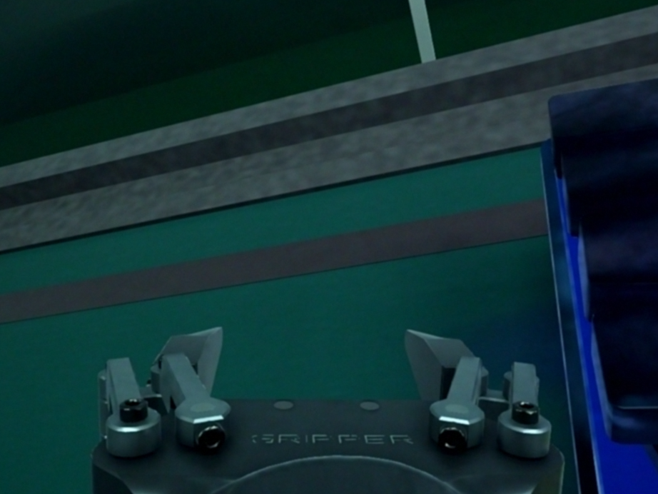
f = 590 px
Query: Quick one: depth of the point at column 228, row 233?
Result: 54.3 cm
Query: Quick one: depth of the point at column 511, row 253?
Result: 43.1 cm
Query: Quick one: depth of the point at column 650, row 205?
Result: 27.3 cm
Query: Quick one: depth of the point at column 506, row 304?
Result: 40.3 cm
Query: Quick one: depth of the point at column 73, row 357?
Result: 49.6 cm
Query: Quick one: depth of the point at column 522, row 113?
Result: 52.9 cm
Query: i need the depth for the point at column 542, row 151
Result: 33.4 cm
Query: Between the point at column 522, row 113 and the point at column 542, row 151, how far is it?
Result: 21.3 cm
